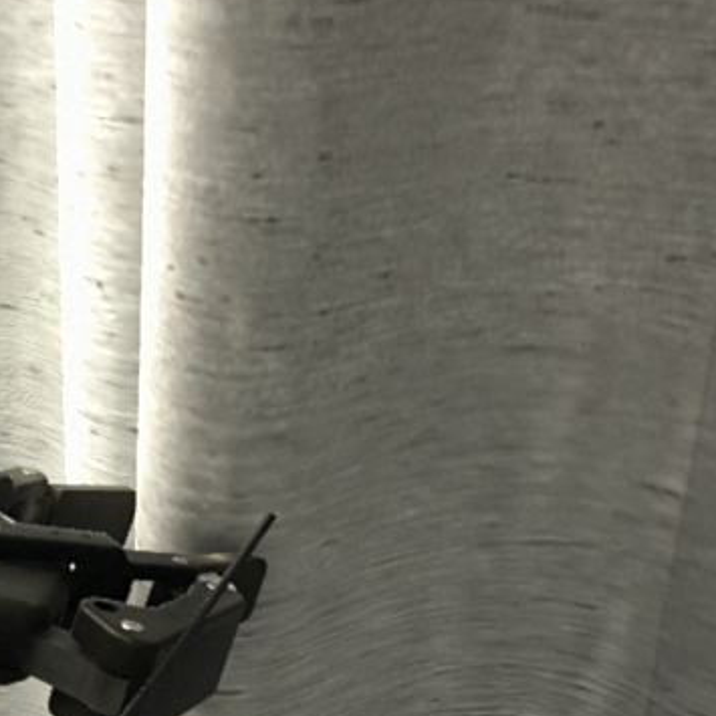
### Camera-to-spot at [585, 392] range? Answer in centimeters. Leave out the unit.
41.4

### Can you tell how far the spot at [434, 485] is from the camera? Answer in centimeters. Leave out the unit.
41.8

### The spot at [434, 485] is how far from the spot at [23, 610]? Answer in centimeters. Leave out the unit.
15.9

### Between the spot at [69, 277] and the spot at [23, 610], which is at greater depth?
spot at [69, 277]

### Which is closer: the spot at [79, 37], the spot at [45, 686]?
spot at [79, 37]

